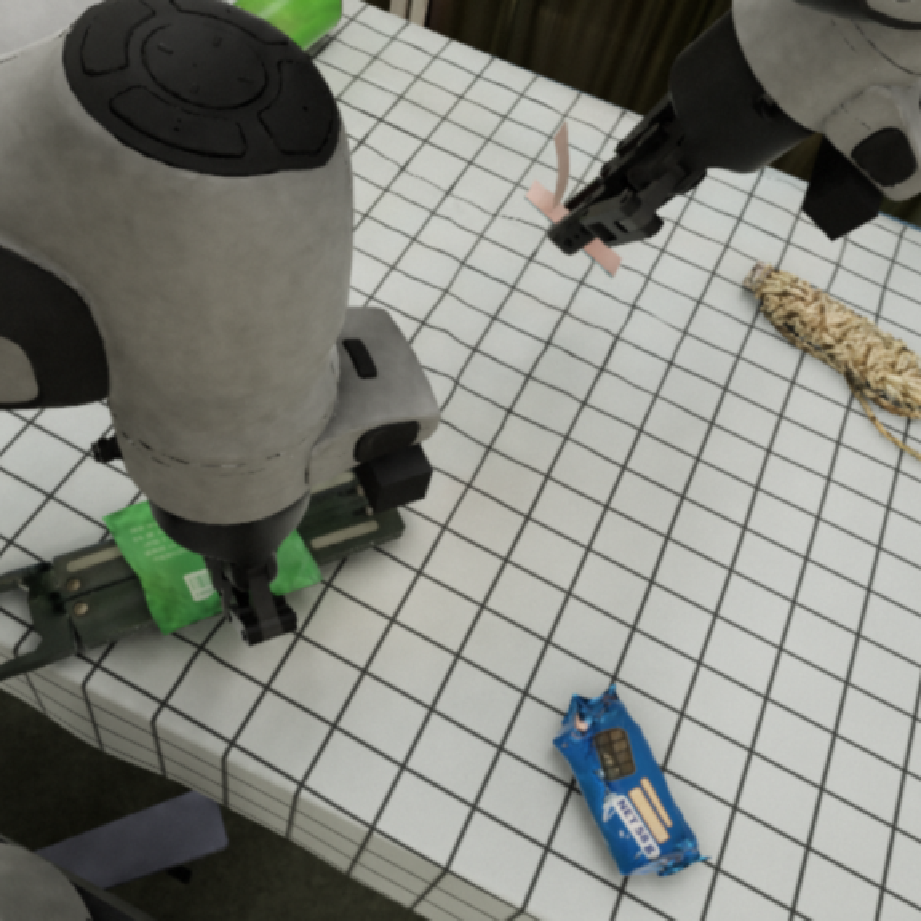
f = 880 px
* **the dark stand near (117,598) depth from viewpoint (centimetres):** 52.5
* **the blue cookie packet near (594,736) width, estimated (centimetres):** 4.6
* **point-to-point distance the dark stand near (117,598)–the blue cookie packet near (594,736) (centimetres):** 29.0
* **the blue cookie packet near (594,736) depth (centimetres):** 50.0
